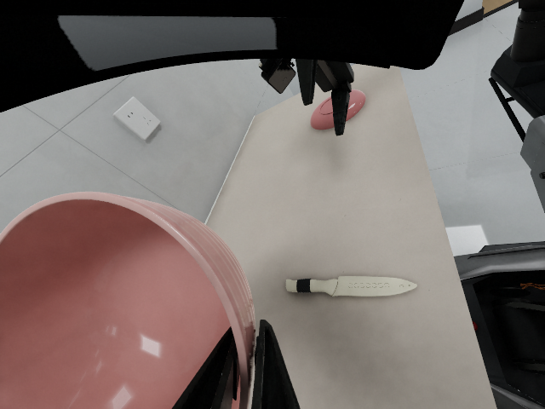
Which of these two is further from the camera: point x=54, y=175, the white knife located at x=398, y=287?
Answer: Point x=54, y=175
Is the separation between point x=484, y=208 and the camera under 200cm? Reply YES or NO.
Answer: YES
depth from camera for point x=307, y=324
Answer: 32.7cm
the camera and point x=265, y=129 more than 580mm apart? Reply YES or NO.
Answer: YES
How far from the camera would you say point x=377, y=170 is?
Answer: 42.4cm
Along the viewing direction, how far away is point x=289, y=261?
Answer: 41.4cm
